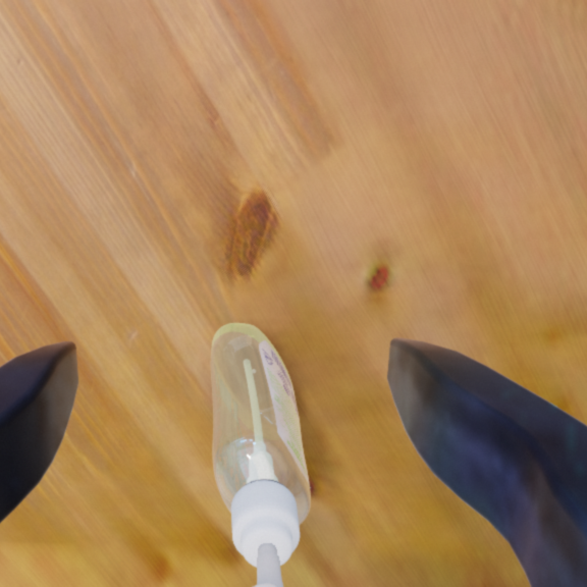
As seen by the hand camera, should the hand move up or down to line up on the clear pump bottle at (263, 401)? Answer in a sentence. In the wrist camera image, pointing straight at the clear pump bottle at (263, 401) requires the gripper to move down.
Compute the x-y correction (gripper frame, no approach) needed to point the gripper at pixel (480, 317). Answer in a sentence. It's 152 millimetres right and 61 millimetres down in the gripper's frame.
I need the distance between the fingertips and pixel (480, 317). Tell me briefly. Pixel (480, 317) sits 258 millimetres from the gripper's fingertips.
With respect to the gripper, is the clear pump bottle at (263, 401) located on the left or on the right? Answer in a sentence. To line up with the clear pump bottle at (263, 401), the gripper must shift right.
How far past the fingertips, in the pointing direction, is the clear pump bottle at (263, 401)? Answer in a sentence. Along the gripper's pointing direction, the clear pump bottle at (263, 401) lies ahead of the fingertips by 117 millimetres.
